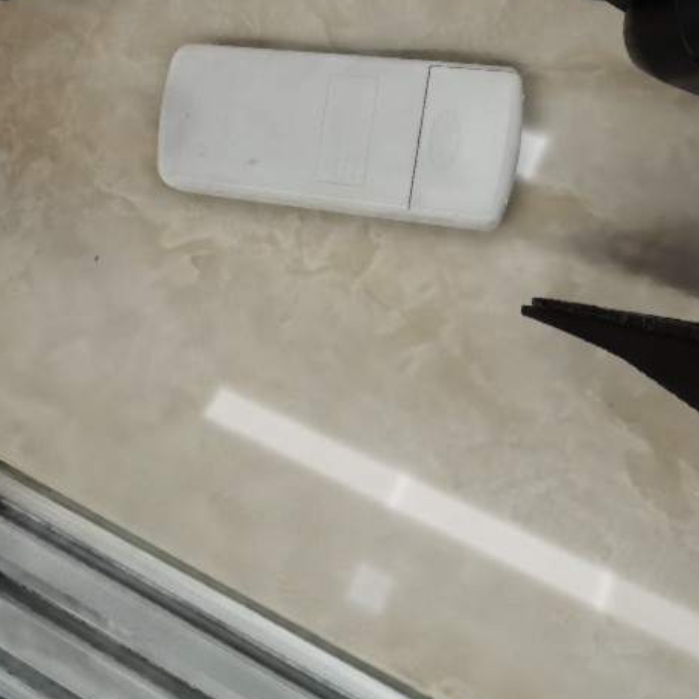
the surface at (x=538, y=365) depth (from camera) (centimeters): 23
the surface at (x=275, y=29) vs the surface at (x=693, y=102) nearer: surface at (x=693, y=102)
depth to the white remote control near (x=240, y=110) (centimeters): 23
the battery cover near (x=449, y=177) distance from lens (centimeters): 21
